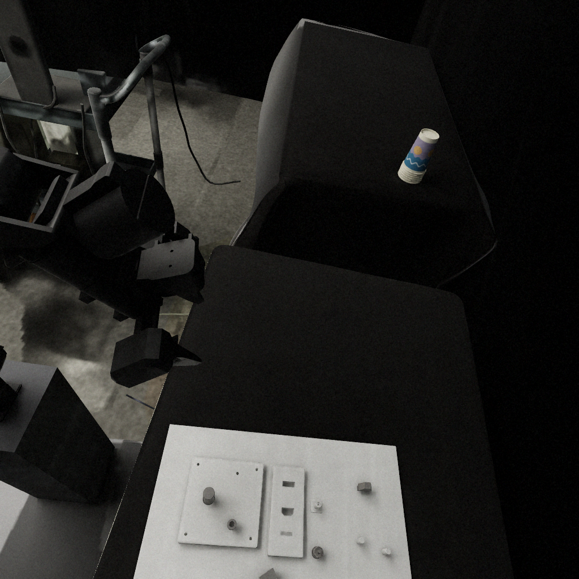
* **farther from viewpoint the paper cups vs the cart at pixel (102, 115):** the paper cups
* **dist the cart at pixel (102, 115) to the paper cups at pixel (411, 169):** 85.2 centimetres
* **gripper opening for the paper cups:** 6.4 centimetres
